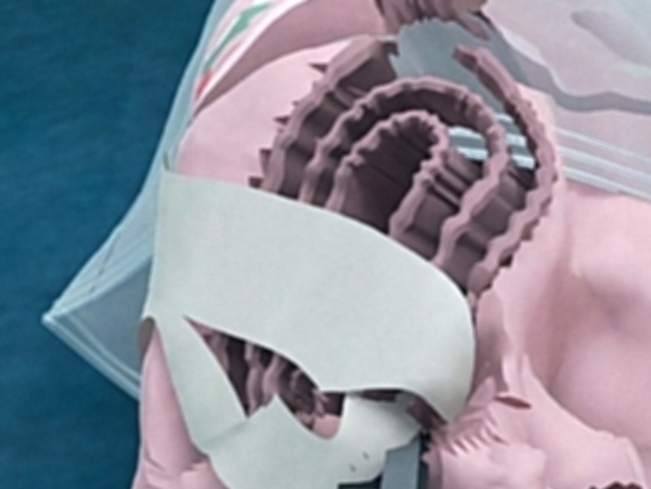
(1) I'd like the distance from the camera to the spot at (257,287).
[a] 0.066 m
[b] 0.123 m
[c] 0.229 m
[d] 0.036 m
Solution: [c] 0.229 m
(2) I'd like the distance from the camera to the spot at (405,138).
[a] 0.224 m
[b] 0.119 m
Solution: [a] 0.224 m
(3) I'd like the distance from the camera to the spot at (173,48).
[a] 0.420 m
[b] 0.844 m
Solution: [a] 0.420 m
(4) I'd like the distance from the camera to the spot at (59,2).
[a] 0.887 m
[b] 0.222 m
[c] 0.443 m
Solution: [c] 0.443 m
